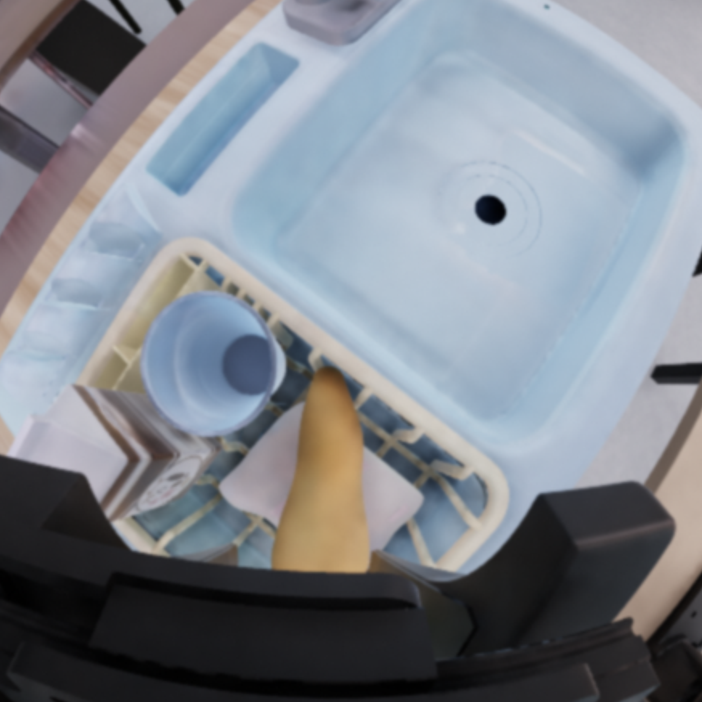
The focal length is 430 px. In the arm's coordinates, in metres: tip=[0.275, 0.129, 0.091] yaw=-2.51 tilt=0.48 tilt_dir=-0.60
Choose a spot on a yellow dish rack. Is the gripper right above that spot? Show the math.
Yellow dish rack: pixel (164, 273)
Going straight down, the gripper lands at: (309, 544)
Offset right in the image: about -0.074 m
Offset up in the image: about 0.110 m
Image right, in the arm's axes = (cos(yaw), sin(yaw)) = (cos(-2.51), sin(-2.51)) = (-0.807, -0.590)
Image up, in the arm's axes = (-sin(yaw), cos(yaw)) = (0.590, -0.807)
Move = offset right * image right + offset up * image up = -0.074 * (-0.807, -0.590) + 0.110 * (0.590, -0.807) = (0.125, -0.045) m
New position = tip + move = (0.275, 0.129) + (0.125, -0.045) = (0.400, 0.084) m
Length of the move = sqrt(0.125^2 + (-0.045)^2) = 0.133 m
Lined up (within 0.02 m)? 0.133 >= 0.02, so no
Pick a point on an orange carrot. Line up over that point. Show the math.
Orange carrot: pixel (330, 518)
Going straight down, the gripper lands at: (309, 544)
Offset right in the image: about 0.007 m
Offset up in the image: about 0.011 m
Image right, in the arm's axes = (cos(yaw), sin(yaw)) = (cos(-2.51), sin(-2.51)) = (-0.807, -0.590)
Image up, in the arm's axes = (-sin(yaw), cos(yaw)) = (0.590, -0.807)
Move = offset right * image right + offset up * image up = 0.007 * (-0.807, -0.590) + 0.011 * (0.590, -0.807) = (0.001, -0.013) m
New position = tip + move = (0.275, 0.129) + (0.001, -0.013) = (0.276, 0.116) m
Length of the move = sqrt(0.001^2 + (-0.013)^2) = 0.013 m
Already lined up (within 0.02 m)? 0.013 < 0.02, so yes
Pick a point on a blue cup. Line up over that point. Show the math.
Blue cup: pixel (185, 360)
Going straight down, the gripper lands at: (309, 544)
Offset right in the image: about -0.055 m
Offset up in the image: about 0.071 m
Image right, in the arm's axes = (cos(yaw), sin(yaw)) = (cos(-2.51), sin(-2.51)) = (-0.807, -0.590)
Image up, in the arm's axes = (-sin(yaw), cos(yaw)) = (0.590, -0.807)
Move = offset right * image right + offset up * image up = -0.055 * (-0.807, -0.590) + 0.071 * (0.590, -0.807) = (0.086, -0.025) m
New position = tip + move = (0.275, 0.129) + (0.086, -0.025) = (0.361, 0.104) m
Length of the move = sqrt(0.086^2 + (-0.025)^2) = 0.090 m
Already lined up (within 0.02 m)? 0.090 >= 0.02, so no
